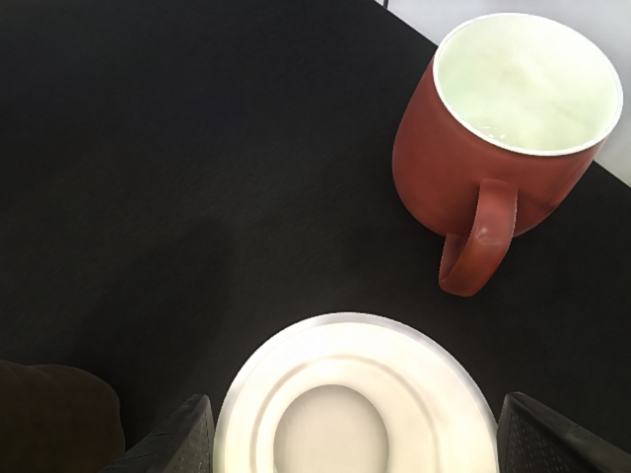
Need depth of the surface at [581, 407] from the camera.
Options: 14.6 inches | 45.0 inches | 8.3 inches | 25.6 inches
8.3 inches
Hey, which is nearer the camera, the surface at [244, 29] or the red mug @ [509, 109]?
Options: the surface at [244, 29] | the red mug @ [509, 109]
the red mug @ [509, 109]
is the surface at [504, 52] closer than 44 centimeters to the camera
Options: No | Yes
Yes
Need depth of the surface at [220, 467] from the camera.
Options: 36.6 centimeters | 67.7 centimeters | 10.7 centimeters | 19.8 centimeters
10.7 centimeters
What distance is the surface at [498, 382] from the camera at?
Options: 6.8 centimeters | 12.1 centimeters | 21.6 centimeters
21.6 centimeters
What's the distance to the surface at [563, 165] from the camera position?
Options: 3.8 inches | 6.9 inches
6.9 inches
